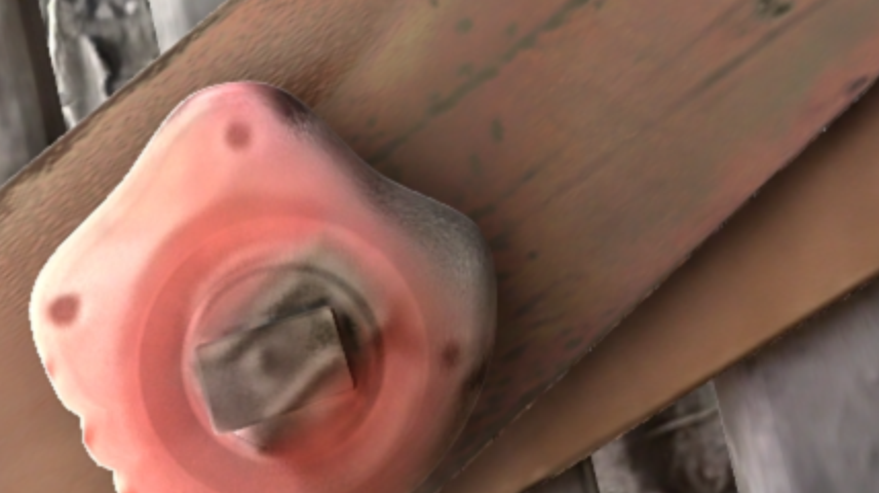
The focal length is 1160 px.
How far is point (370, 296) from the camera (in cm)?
19.7
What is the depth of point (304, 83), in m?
0.225
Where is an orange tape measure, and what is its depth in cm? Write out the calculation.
Location: (218, 292)
Edge pixels: (98, 207), (435, 469)
Span in the image = √((435 − 98)² + (469 − 207)²) = 427 px
Actual span ≈ 7.1 cm
Depth = focal length × actual span / span in the image = 1160 × 7.1 / 427 = 19.3 cm
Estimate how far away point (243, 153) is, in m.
0.195
